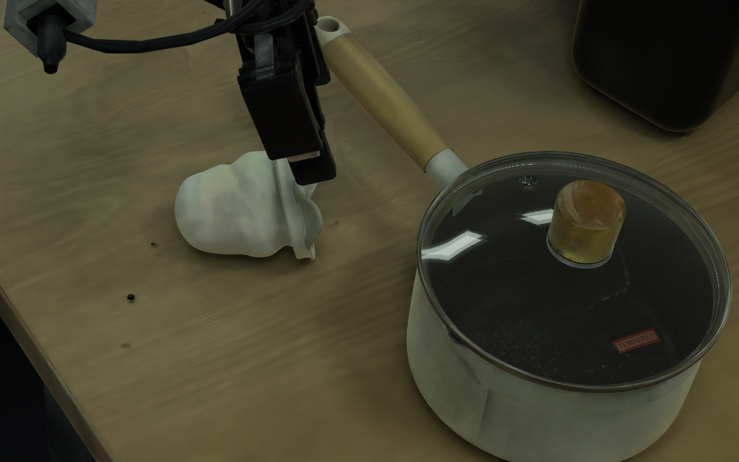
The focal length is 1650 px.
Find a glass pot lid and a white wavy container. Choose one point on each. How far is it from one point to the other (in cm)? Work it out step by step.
Glass pot lid: at (576, 257), depth ≈ 85.1 cm
White wavy container: at (239, 201), depth ≈ 93.3 cm
Difference across the image ≈ 18.3 cm
Depth difference = 93.3 - 85.1 = 8.2 cm
Straight-line distance = √(difference across the image² + depth difference²) = √(18.3² + 8.2²) = 20.1 cm
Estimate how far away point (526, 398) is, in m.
0.841
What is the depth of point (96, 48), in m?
0.704
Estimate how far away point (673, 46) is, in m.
1.019
